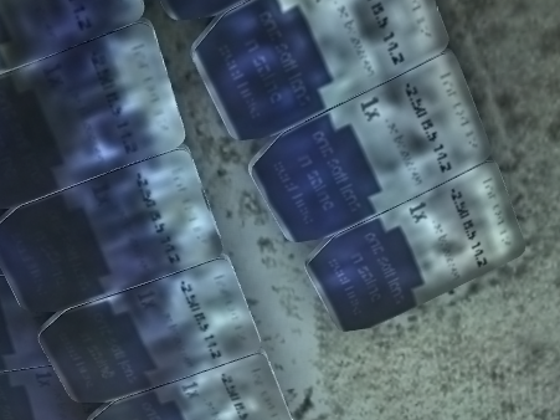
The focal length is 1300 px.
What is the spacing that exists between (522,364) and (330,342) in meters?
0.05

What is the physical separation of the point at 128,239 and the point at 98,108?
33 millimetres

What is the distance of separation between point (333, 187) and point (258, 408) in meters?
0.07

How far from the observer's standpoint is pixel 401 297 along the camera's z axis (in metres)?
0.29

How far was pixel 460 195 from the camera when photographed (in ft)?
0.92

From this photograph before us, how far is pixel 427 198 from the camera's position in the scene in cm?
27.7

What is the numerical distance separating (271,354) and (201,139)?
0.219 ft

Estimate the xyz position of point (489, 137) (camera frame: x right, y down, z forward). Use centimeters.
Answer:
(4.5, -1.5, 28.7)

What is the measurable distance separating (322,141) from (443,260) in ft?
0.15

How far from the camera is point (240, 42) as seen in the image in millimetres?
244

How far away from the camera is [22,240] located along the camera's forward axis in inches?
10.39

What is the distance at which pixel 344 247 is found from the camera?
280 millimetres

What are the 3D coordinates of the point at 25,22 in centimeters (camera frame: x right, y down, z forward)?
(-4.6, -3.4, 23.7)

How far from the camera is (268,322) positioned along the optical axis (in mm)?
314

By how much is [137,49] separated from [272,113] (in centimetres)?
3.0

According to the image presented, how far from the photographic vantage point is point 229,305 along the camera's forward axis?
285mm

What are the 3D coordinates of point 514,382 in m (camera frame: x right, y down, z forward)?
(0.060, 0.044, 0.335)

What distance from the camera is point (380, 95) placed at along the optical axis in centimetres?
25.9
